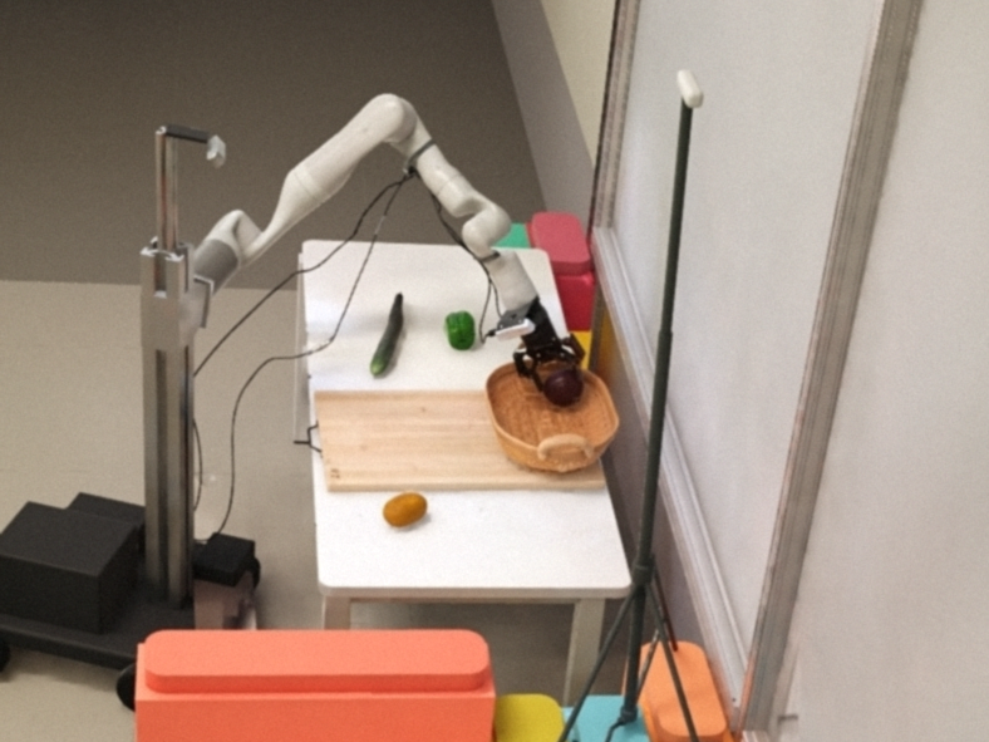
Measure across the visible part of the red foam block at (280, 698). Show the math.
Physical size ~ 60.6 cm
Opposite edges: (135, 698), (495, 698)
Size in pixels = 495 - 135 = 360 px
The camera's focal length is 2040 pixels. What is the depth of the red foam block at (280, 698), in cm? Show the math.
Depth = focal length * physical size / size in pixels = 2040 * 60.6 / 360 = 343.4 cm
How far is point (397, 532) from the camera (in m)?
3.999
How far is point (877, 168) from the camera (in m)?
3.076
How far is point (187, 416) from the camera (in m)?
4.172
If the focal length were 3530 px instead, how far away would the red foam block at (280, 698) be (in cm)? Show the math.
Depth = focal length * physical size / size in pixels = 3530 * 60.6 / 360 = 594.2 cm
